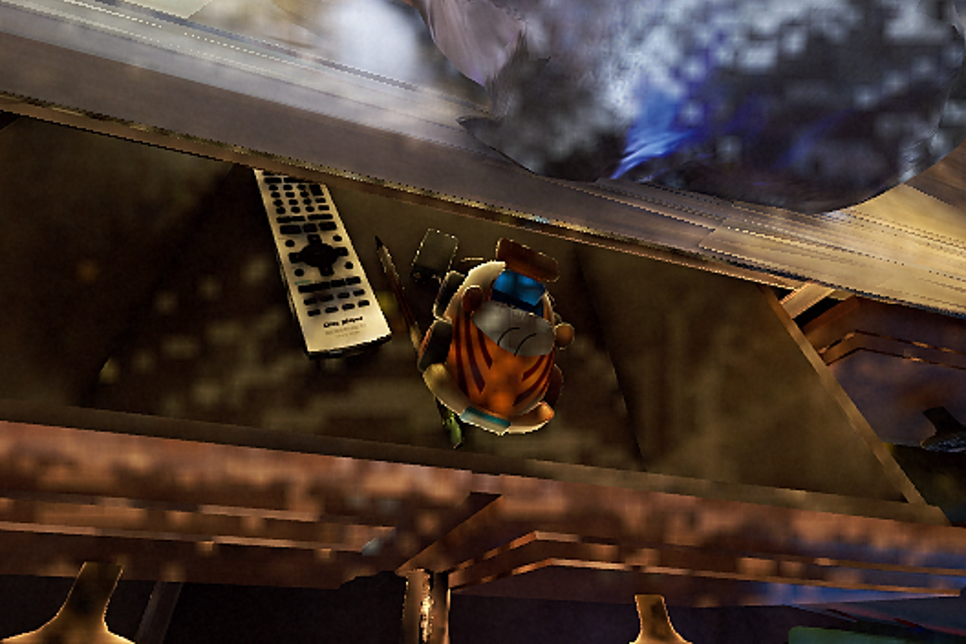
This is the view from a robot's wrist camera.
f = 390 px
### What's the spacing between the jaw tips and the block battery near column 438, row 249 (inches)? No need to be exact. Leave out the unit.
9

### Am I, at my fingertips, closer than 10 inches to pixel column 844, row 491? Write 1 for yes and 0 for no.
1

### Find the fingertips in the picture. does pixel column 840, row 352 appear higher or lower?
higher

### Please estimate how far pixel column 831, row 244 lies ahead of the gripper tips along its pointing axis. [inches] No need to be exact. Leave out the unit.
1

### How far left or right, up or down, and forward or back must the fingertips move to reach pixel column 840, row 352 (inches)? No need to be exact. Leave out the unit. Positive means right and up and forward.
(8, 2, 3)

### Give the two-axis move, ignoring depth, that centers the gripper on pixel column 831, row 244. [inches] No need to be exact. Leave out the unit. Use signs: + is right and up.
(5, 4)

